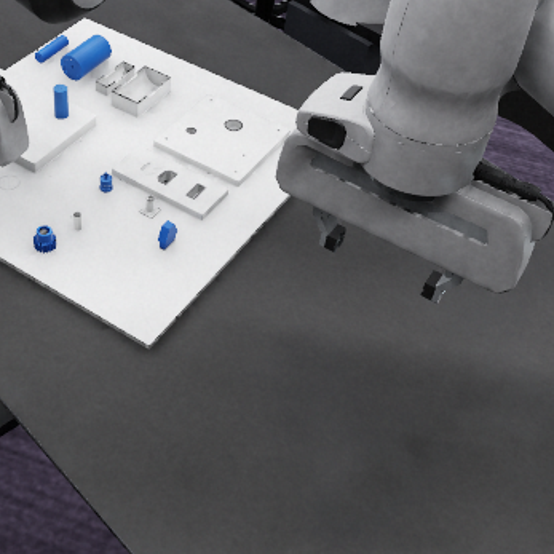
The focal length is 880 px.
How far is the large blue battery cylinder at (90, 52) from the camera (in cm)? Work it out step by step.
Actual span ≈ 6.7 cm
Edges: (64, 73), (108, 40)
Span in the image = √((108 − 64)² + (73 − 40)²) = 55 px
Depth = focal length × actual span / span in the image = 880 × 6.7 / 55 = 107.2 cm
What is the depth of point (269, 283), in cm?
85.0
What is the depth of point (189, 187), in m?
0.918
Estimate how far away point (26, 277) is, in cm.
84.3
